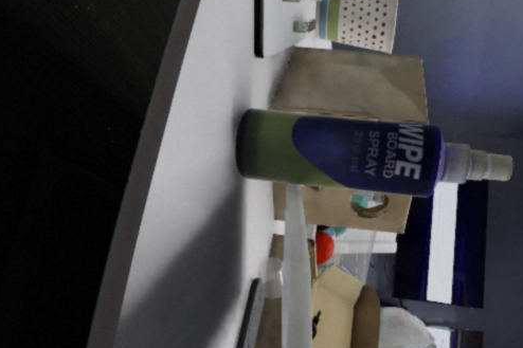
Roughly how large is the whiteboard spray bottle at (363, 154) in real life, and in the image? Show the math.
Actual span ≈ 13.9 cm
Endpoints: (235, 143), (444, 162)
Apparent span = sqrt((444 - 235)^2 + (162 - 143)^2) = 210 px
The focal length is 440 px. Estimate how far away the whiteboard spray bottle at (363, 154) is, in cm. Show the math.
Distance = focal length * actual span / apparent span = 440 * 13.9 / 210 = 29.1 cm
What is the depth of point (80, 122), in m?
1.356
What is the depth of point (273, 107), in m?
0.392
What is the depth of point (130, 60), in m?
1.603
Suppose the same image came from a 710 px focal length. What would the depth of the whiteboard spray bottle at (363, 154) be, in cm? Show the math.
Distance = focal length * actual span / apparent span = 710 * 13.9 / 210 = 47.0 cm
